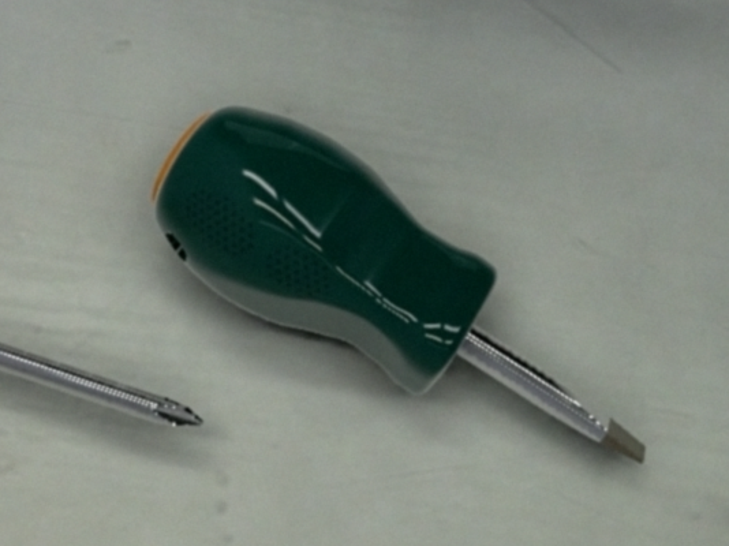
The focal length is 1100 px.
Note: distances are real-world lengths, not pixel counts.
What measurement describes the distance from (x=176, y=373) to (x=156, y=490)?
2.2cm

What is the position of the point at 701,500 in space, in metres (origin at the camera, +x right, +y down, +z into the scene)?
(0.060, 0.041, 0.198)

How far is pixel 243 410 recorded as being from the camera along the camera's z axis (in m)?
0.203

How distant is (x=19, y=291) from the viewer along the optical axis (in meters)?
0.211

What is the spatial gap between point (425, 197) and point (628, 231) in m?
0.041

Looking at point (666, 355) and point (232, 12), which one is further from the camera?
point (232, 12)

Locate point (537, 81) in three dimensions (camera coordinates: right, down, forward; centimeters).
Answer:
(3.7, -4.1, 23.3)

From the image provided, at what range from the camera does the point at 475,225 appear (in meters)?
0.219

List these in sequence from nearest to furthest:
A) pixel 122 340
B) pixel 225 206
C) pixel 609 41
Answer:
pixel 225 206, pixel 122 340, pixel 609 41

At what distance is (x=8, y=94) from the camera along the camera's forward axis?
22.8cm

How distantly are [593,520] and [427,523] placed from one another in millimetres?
29

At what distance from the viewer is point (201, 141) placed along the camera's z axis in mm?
187

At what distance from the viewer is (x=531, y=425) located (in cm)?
20.3

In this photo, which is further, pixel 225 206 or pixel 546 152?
pixel 546 152

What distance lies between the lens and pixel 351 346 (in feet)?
0.683

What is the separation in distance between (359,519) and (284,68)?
9.6cm

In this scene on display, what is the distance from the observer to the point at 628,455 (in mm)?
192
